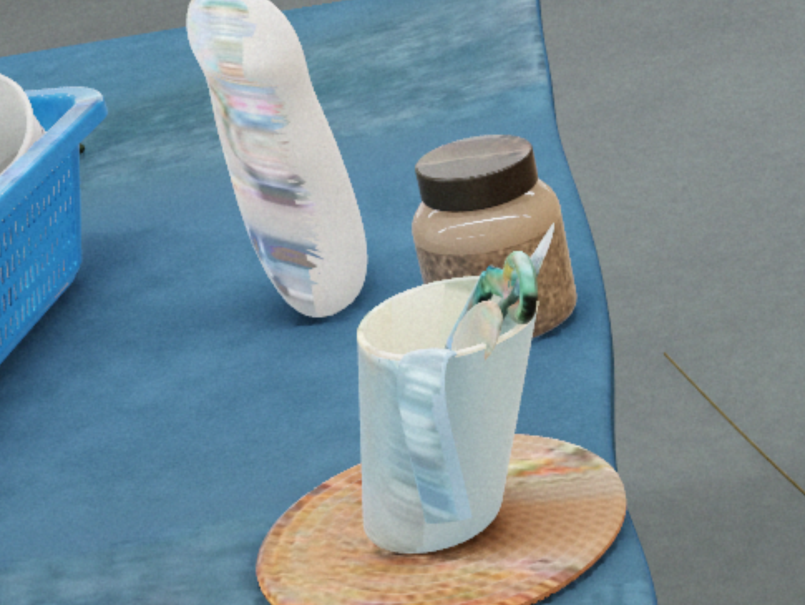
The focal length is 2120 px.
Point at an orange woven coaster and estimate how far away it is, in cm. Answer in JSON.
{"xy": [324, 557], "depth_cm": 92.4}
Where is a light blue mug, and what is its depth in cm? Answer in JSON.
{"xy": [450, 426], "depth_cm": 87.6}
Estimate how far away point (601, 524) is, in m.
0.91
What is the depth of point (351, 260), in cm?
117.5
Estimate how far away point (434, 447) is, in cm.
84.4
